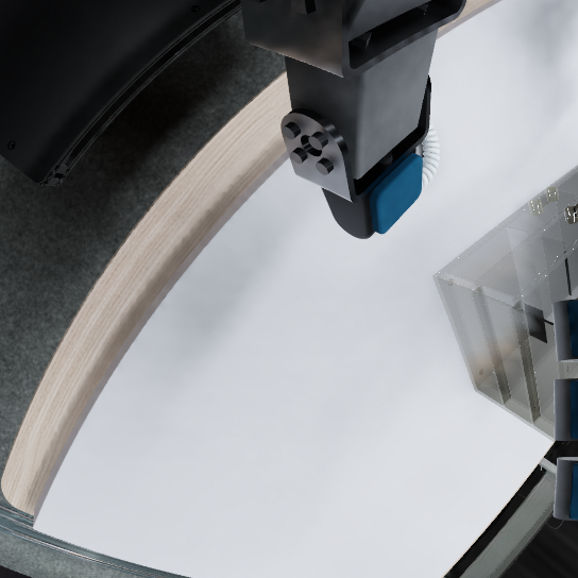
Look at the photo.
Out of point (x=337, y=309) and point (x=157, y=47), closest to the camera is point (x=337, y=309).
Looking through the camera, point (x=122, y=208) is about thirty inches away.
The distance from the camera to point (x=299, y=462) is eleven inches.
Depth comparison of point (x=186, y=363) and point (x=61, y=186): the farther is point (x=61, y=186).
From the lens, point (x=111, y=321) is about nine inches away.
